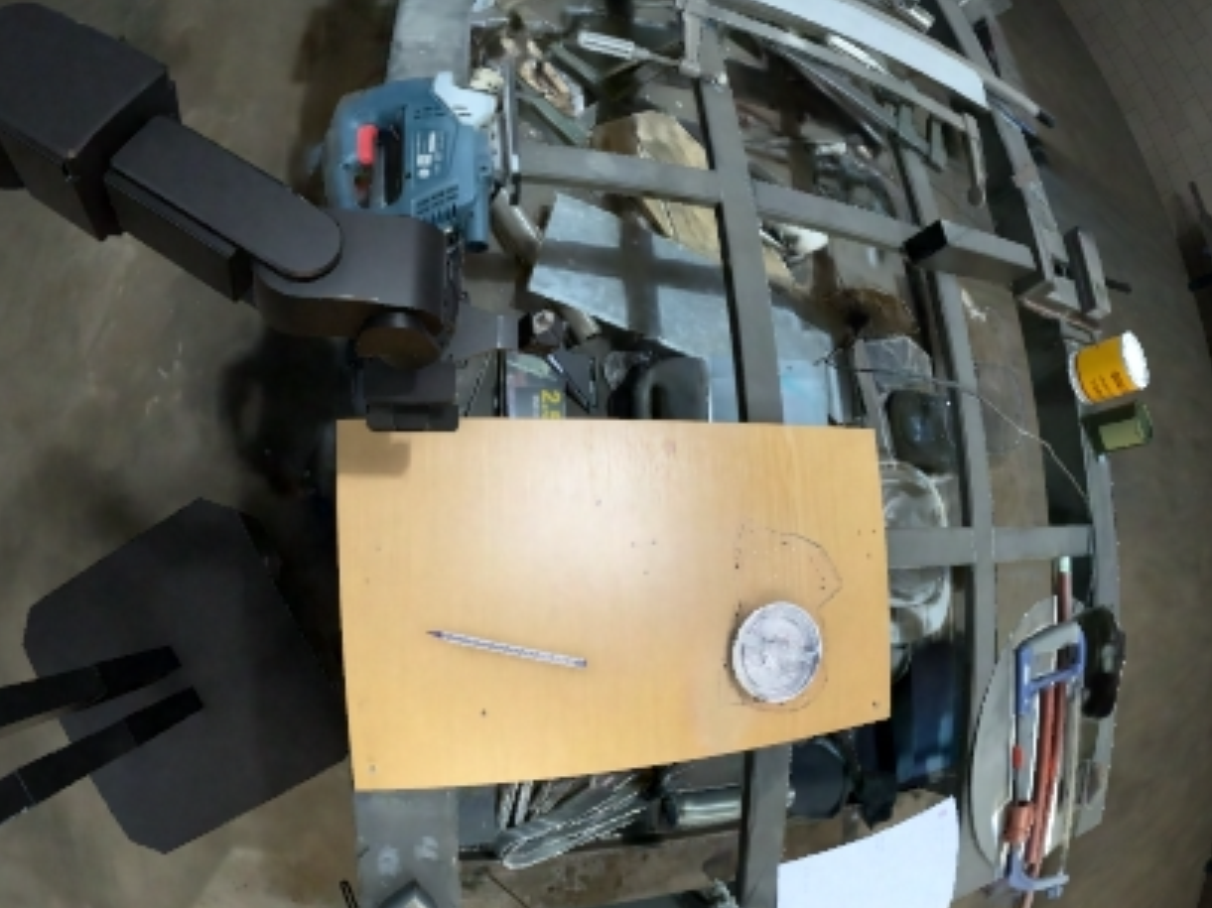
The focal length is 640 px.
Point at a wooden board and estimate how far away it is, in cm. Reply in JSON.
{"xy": [528, 549], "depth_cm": 57.9}
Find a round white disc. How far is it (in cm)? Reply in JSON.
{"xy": [760, 641], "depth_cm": 59.2}
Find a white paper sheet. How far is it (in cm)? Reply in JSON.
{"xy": [835, 897], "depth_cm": 61.1}
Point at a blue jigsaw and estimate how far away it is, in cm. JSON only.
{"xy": [430, 132], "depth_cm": 56.5}
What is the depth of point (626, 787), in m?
0.847
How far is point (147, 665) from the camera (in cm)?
98.6
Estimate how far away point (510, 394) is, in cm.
88.3
